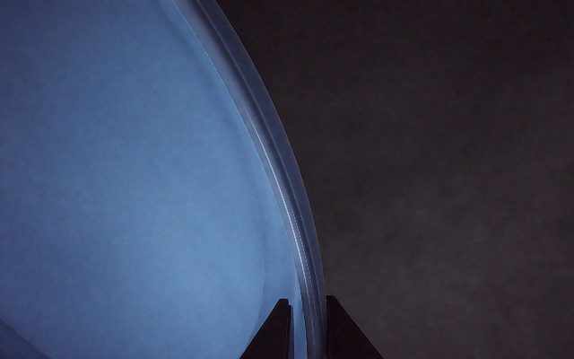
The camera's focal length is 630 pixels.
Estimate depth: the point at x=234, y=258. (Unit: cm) 14.7 cm
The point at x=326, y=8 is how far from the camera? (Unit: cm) 18.3 cm
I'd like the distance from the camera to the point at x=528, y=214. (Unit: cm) 17.8 cm
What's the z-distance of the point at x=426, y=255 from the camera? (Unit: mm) 201 mm
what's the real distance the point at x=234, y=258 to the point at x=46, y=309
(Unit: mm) 87 mm
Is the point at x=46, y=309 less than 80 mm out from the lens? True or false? false
